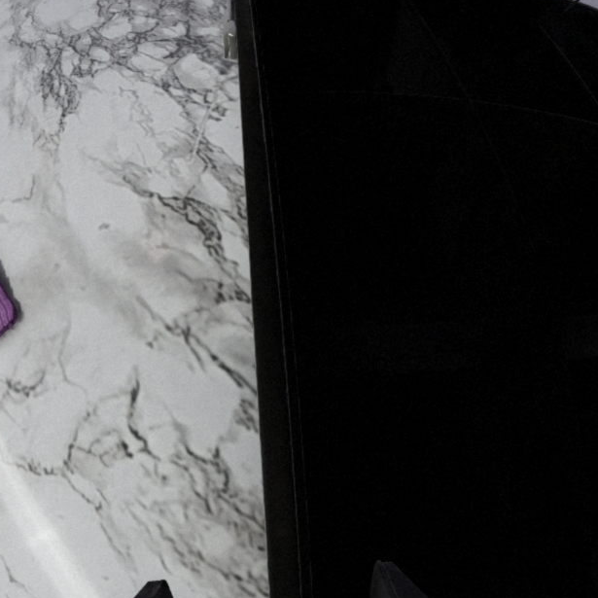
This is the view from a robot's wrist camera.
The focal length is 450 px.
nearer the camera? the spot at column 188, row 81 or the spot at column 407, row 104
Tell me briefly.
Going with the spot at column 407, row 104.

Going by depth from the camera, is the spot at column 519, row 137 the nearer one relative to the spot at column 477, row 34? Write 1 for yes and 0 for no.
1

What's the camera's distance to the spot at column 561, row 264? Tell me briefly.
I'd estimate 187 mm.

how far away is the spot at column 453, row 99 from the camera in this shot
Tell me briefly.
Somewhere near 151 mm.

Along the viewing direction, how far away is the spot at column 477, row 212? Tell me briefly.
It's roughly 152 mm from the lens.

